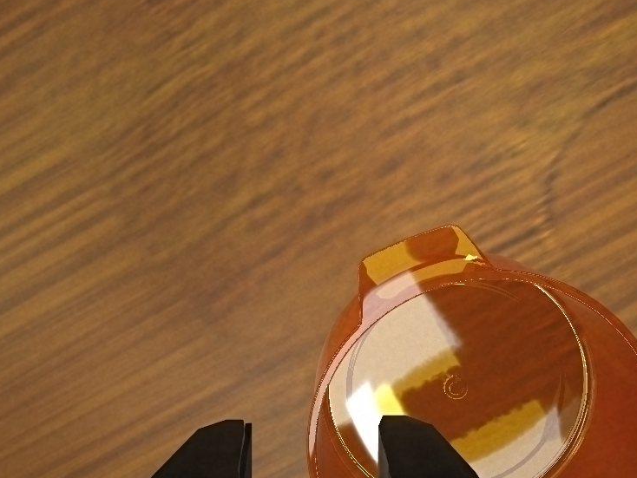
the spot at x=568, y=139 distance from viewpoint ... 19.8 centimeters.
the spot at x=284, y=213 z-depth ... 20.1 centimeters.
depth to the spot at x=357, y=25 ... 19.3 centimeters.
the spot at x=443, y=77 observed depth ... 19.5 centimeters.
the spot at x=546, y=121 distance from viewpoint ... 19.7 centimeters.
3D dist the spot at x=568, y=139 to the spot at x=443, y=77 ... 3.8 centimeters.
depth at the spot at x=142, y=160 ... 19.8 centimeters.
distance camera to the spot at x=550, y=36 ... 19.3 centimeters.
